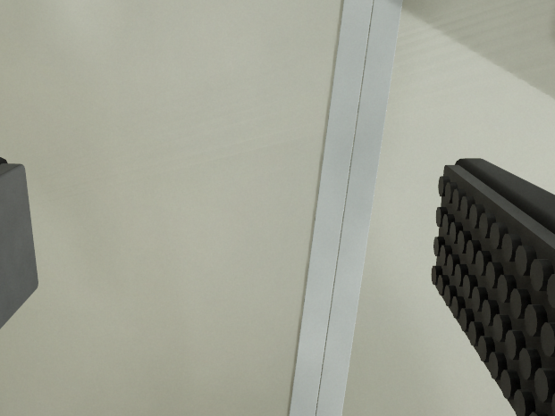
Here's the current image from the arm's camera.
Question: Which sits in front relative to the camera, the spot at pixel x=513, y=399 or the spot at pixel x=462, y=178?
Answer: The spot at pixel x=513, y=399

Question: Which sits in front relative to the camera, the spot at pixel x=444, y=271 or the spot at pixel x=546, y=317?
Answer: The spot at pixel x=546, y=317

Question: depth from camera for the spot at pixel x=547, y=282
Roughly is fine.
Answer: 2 inches

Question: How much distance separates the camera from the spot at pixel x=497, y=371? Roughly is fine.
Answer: 3 inches

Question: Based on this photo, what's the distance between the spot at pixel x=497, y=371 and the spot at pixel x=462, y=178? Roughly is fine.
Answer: 1 inch

